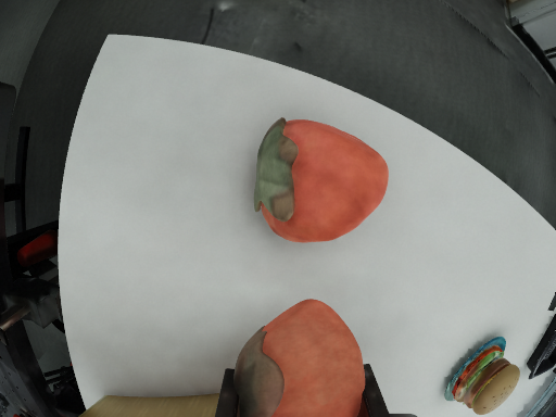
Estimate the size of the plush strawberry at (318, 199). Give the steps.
True size: about 4.4 cm
Opposite edges: (314, 242), (327, 125)
Size in the image = sqrt((327 - 314)^2 + (242 - 125)^2) = 118 px
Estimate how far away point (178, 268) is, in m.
0.138
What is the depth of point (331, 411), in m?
0.060
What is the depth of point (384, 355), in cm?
16.2
